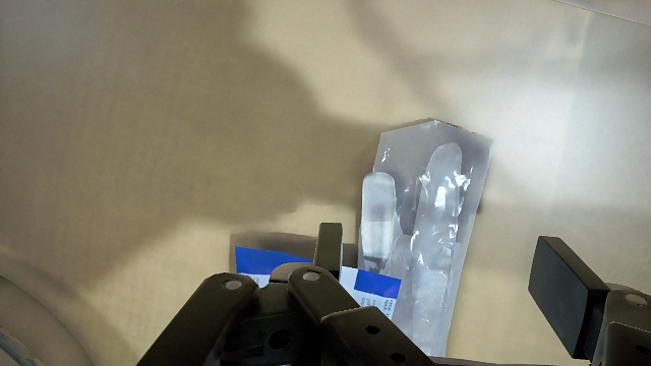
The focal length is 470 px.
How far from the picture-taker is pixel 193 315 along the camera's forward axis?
10.0 cm

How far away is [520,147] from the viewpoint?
195mm

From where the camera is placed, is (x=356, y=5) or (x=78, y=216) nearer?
(x=356, y=5)

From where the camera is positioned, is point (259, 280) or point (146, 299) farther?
point (146, 299)

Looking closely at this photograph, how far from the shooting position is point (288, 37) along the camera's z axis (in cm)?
18.7

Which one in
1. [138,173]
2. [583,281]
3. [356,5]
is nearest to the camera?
[583,281]

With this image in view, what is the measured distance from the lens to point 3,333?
199 mm

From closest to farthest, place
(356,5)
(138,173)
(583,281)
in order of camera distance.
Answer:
(583,281)
(356,5)
(138,173)

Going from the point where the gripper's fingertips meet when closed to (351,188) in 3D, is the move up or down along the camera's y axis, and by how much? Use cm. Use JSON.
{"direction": "up", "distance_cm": 2.1}

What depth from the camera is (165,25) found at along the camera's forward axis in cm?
18.8

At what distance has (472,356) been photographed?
22.6cm

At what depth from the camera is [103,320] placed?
232 mm

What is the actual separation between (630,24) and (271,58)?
138mm

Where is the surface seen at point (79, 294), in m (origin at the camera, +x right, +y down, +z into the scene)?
(-0.119, 0.054, 0.228)

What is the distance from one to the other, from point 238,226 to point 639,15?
0.181m

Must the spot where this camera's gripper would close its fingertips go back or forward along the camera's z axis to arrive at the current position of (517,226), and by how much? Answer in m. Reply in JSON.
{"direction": "forward", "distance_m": 0.036}

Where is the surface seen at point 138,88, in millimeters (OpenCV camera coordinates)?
(-78, -39, 196)

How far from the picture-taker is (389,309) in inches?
7.60

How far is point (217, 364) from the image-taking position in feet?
0.314

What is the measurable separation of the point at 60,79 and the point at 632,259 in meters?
0.257

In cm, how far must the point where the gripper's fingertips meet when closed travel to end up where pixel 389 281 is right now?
3.0

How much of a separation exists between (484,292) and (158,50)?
176 millimetres

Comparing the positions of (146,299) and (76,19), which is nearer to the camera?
(76,19)

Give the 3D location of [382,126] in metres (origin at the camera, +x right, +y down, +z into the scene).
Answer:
(0.024, -0.023, 0.195)

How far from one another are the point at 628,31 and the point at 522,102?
0.148 feet

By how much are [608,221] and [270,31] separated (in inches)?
6.42

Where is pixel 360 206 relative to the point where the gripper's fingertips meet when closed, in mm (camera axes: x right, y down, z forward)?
(-23, -13, 37)
